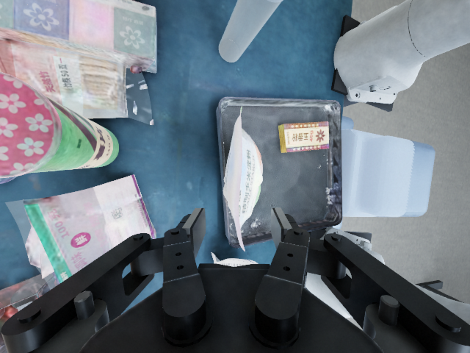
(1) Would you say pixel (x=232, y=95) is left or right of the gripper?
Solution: left
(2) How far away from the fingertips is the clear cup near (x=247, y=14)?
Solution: 0.267 m
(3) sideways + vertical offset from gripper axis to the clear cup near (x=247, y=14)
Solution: 0.009 m right; 0.218 m up
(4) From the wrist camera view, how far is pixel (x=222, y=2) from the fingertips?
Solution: 0.418 m
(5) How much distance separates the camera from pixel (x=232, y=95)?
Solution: 0.386 m
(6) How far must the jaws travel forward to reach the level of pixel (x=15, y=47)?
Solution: 0.129 m
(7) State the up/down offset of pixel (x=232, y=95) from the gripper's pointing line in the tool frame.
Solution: 0.139 m up
